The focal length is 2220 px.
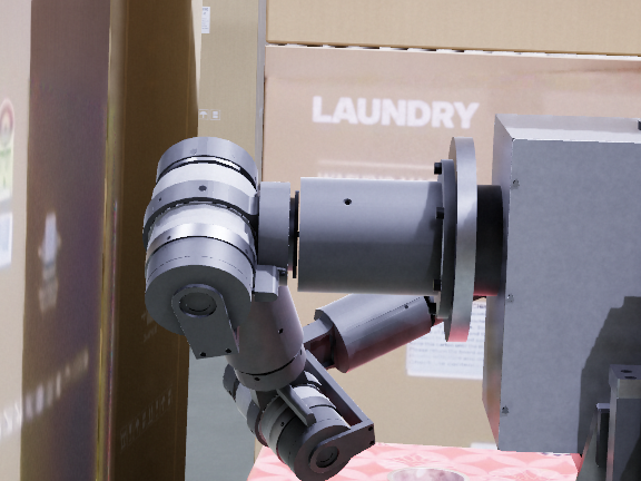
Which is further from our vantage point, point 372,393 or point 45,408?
point 45,408

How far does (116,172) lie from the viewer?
345.1 cm

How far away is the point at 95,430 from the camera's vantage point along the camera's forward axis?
3.451 m

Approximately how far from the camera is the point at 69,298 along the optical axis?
3257mm

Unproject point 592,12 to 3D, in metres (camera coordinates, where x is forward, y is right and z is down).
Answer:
(2.830, 0.347, -0.290)

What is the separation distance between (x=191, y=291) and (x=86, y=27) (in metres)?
1.558

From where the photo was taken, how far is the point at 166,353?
3864 millimetres

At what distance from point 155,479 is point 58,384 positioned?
66.1 cm

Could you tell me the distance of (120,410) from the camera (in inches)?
141.36

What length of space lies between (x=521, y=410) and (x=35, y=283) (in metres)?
1.459

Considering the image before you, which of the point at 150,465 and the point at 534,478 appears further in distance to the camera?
the point at 150,465

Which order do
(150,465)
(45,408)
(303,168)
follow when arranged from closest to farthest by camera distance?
(303,168)
(45,408)
(150,465)

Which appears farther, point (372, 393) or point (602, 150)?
point (372, 393)

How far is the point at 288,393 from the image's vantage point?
1988mm

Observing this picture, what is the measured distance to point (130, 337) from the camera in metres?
3.617

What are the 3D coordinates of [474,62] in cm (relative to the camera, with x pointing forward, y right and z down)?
(283.7, 19.7, -22.7)

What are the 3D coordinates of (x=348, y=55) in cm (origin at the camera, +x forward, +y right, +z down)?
(285.1, 3.6, -23.8)

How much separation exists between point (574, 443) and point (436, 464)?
818 mm

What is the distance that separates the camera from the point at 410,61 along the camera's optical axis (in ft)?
9.334

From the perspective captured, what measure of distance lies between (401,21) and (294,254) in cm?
112.1

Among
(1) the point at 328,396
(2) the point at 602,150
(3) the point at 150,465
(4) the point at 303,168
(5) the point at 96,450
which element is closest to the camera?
(2) the point at 602,150

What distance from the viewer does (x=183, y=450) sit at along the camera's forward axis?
404.8 centimetres

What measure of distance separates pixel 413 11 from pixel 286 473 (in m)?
0.674
